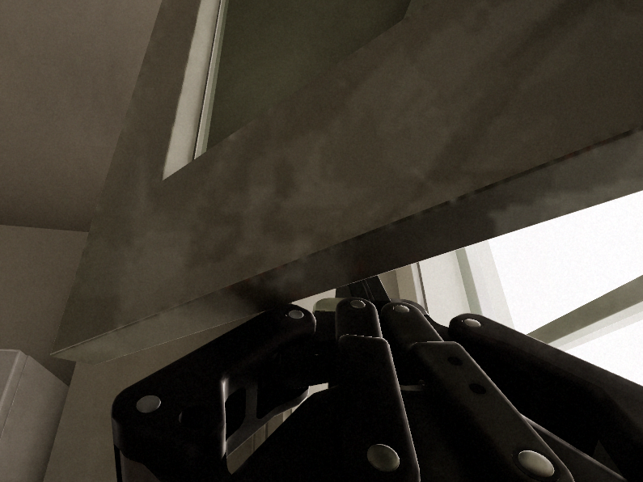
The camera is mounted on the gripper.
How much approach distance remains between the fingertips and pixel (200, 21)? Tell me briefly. Estimated 9 centimetres.
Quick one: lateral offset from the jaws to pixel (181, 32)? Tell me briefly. Should be 8 centimetres to the left.
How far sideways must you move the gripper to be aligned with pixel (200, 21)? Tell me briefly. Best guess: 7 centimetres to the left.
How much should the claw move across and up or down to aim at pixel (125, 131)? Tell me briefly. About 11 centimetres to the left and 5 centimetres up.
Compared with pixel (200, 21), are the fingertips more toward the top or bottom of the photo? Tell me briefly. The fingertips are nearer the bottom of the photo than pixel (200, 21).
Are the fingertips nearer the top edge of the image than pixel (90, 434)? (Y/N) Y.
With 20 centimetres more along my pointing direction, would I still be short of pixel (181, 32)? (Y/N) N.
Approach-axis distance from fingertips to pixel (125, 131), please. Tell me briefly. Pixel (125, 131): 7 centimetres.
